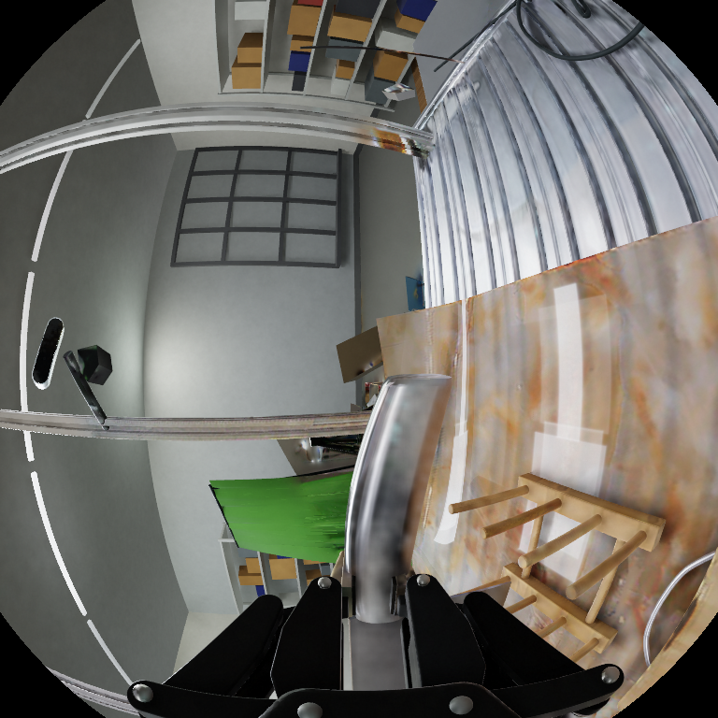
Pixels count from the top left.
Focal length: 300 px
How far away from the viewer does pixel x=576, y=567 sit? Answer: The depth of pixel x=576, y=567 is 7.0 inches.
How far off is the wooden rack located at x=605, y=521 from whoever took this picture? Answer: The wooden rack located at x=605, y=521 sits 6.0 inches from the camera.
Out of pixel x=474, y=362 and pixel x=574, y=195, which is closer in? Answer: When pixel x=474, y=362 and pixel x=574, y=195 are compared by distance to the camera, the closer is pixel x=574, y=195.
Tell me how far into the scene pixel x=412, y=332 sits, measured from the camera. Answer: The z-distance from the camera to pixel x=412, y=332 is 17.3 inches.
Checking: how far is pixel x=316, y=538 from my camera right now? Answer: The depth of pixel x=316, y=538 is 69.1 inches.
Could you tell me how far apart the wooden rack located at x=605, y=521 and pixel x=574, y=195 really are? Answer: Straight-line distance, the wooden rack located at x=605, y=521 to pixel x=574, y=195: 10.8 inches.
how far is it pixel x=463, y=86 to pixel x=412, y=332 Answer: The direct distance between pixel x=463, y=86 and pixel x=412, y=332 works out to 16.1 inches.
